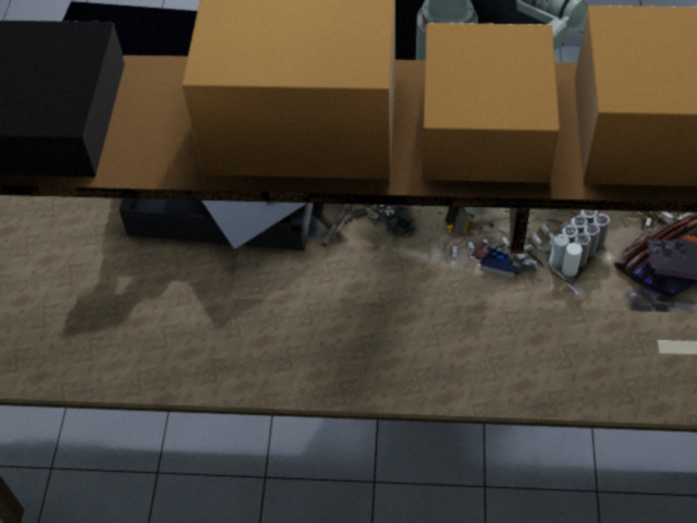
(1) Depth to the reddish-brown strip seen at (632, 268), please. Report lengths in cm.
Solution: 246cm.
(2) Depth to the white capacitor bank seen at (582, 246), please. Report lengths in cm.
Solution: 242cm.
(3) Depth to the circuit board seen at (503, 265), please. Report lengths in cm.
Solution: 247cm.
